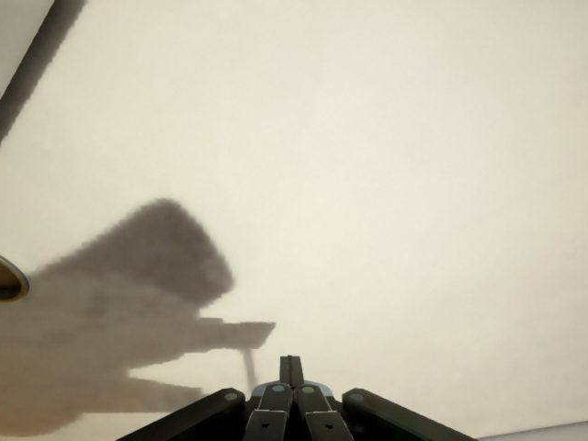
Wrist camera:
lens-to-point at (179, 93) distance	10.2 centimeters
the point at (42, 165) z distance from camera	11.8 centimeters
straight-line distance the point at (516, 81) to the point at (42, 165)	20.0 centimeters
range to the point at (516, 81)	10.4 centimeters
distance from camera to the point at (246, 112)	10.7 centimeters
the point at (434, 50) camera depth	9.7 centimeters
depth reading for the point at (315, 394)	10.7 centimeters
